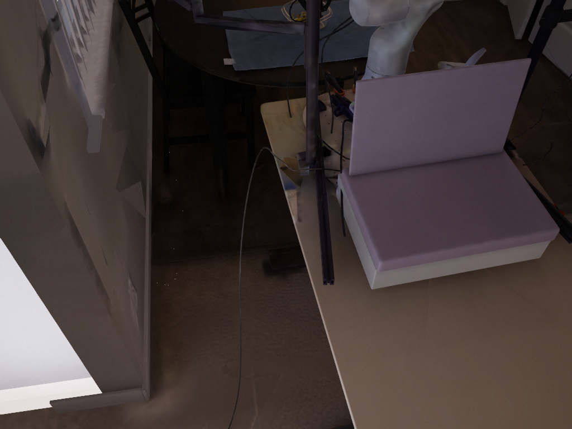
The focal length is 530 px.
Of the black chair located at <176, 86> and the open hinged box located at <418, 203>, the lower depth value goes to the open hinged box.
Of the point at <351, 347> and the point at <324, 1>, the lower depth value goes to the point at <351, 347>.
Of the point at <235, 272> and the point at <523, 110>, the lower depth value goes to the point at <235, 272>.
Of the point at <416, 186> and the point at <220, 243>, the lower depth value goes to the point at <416, 186>.
